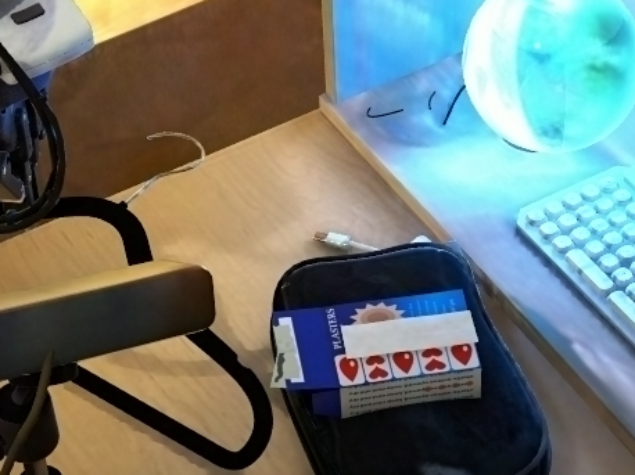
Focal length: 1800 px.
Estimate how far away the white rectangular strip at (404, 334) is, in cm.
124.6
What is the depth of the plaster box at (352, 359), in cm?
121.5
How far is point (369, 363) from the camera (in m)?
1.216
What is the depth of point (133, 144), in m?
1.789
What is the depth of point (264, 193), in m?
1.474
